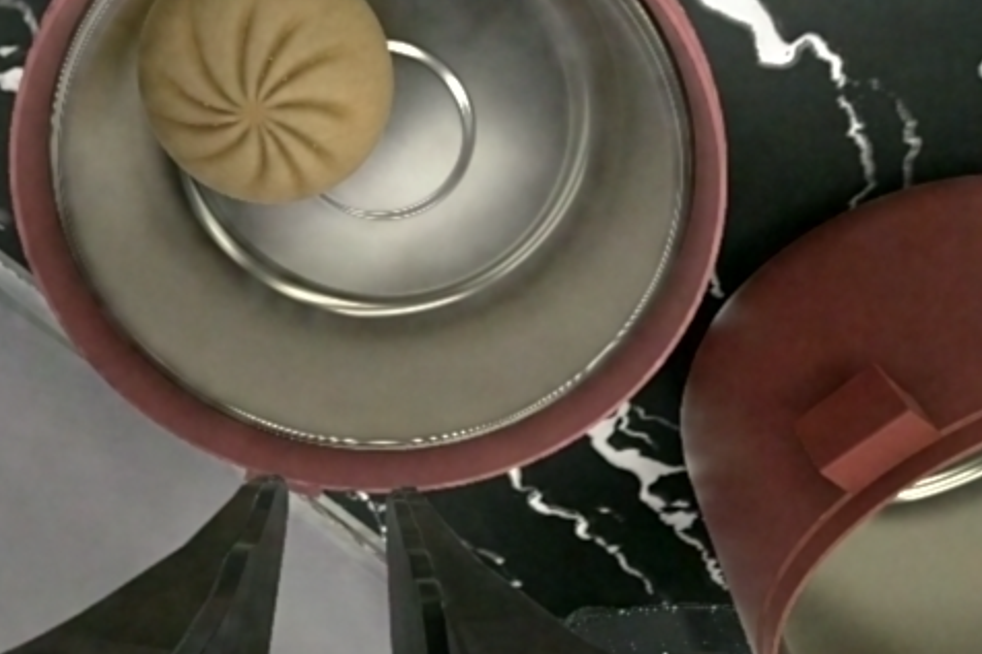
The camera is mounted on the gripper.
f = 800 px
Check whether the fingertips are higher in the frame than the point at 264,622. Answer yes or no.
Yes
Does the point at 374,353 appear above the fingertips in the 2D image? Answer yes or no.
Yes
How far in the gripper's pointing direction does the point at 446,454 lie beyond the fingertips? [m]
0.043 meters
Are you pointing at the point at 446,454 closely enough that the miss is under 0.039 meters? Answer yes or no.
No
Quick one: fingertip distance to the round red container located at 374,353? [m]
0.098 meters
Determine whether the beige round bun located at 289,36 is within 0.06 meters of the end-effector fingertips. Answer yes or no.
No
